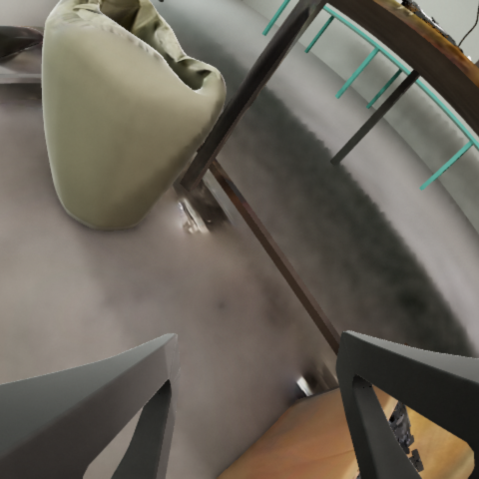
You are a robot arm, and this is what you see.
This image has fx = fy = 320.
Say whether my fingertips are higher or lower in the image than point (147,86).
Lower

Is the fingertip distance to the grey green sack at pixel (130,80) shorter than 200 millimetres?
Nope

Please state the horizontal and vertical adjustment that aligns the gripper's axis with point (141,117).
Left: 151 millimetres; up: 126 millimetres

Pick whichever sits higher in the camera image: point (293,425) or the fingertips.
The fingertips

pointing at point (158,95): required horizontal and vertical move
Left: 123 millimetres; up: 157 millimetres

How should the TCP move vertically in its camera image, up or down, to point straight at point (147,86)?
Up

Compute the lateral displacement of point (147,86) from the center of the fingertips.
Left: 137 millimetres

